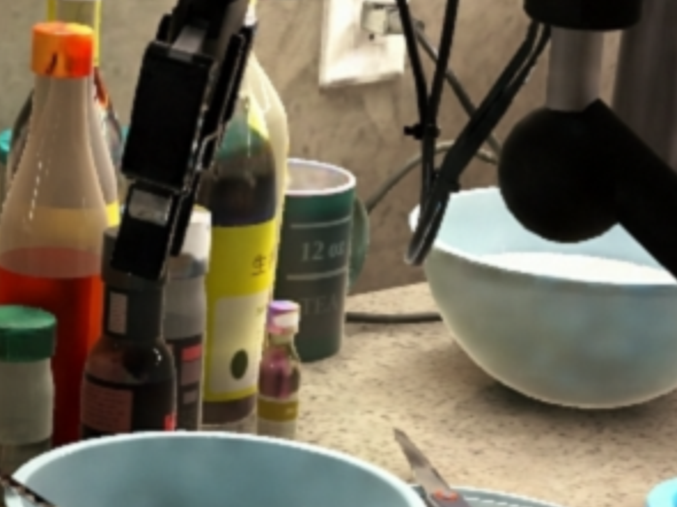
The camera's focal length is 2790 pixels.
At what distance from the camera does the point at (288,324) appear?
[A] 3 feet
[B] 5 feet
B
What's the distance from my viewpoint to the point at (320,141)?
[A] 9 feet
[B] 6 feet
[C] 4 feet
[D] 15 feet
B
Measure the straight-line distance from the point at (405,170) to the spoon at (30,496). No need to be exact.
2 feet
